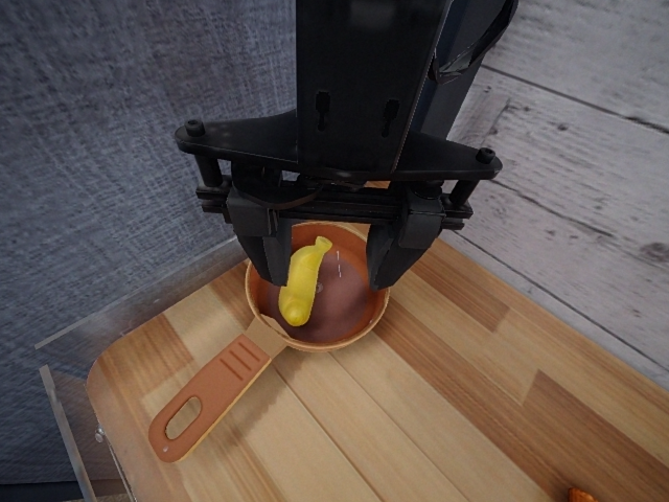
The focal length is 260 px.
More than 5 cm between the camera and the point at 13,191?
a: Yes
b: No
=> a
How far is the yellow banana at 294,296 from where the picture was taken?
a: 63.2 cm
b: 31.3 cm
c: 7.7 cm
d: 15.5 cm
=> d
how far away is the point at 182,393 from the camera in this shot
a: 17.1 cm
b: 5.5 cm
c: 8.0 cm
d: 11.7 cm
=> d
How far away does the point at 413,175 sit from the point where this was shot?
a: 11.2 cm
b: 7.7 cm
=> b
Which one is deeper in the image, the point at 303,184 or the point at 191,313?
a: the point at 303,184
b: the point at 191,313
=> b
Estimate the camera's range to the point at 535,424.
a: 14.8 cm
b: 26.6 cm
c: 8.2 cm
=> a
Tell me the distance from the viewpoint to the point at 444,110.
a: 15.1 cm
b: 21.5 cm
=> a
